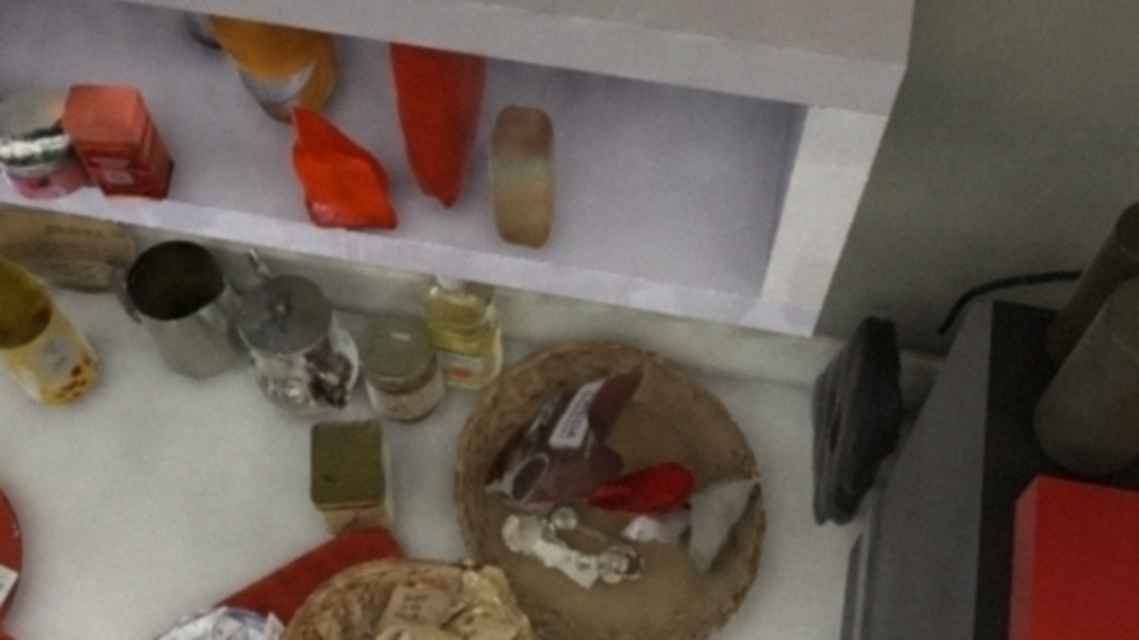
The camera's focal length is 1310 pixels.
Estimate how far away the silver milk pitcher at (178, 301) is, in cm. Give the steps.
Physical span: about 14.9 cm
Edges: (149, 249), (220, 375)
Apparent span = sqrt((220 - 149)^2 + (375 - 249)^2) = 145 px
Distance = focal length * physical span / apparent span = 1310 * 14.9 / 145 = 134.6 cm
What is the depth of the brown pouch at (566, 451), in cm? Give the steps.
Physical span: about 17.5 cm
Edges: (514, 507), (642, 371)
Apparent span = sqrt((642 - 514)^2 + (507 - 371)^2) = 187 px
Distance = focal length * physical span / apparent span = 1310 * 17.5 / 187 = 122.6 cm
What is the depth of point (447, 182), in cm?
84.7
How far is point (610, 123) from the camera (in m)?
0.91
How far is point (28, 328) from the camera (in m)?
1.24
